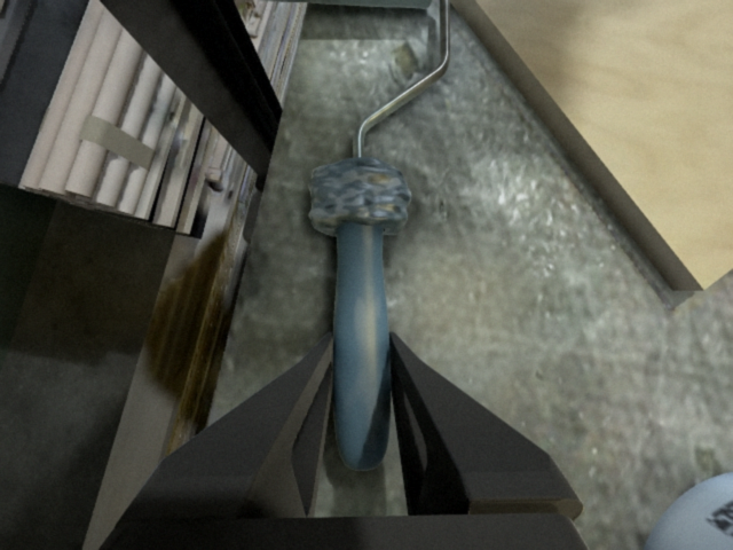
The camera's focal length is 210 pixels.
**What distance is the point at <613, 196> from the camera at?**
About 0.125 meters.

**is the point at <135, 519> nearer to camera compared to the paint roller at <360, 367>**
Yes.

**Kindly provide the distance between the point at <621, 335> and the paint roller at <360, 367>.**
About 0.154 meters.

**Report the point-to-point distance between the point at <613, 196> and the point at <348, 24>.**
About 0.195 meters.

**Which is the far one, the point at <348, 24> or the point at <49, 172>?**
The point at <49, 172>.

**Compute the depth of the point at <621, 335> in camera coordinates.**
About 0.123 meters.

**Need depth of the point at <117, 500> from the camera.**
About 0.647 meters.

